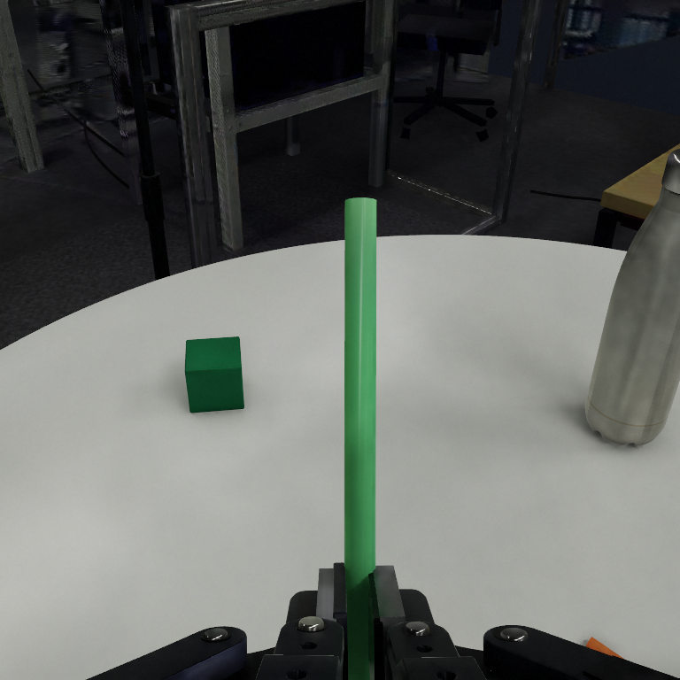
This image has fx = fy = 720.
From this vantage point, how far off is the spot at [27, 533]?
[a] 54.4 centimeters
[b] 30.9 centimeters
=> a
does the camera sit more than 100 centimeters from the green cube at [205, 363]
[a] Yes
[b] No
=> b
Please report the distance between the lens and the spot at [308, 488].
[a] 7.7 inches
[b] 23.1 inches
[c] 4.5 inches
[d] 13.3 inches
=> b
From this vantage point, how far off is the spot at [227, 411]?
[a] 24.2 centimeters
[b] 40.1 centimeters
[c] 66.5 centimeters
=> c
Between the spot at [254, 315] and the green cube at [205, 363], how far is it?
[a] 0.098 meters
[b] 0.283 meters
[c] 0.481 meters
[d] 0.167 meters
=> d
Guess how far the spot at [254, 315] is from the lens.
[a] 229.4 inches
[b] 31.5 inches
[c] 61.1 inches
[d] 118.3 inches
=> b
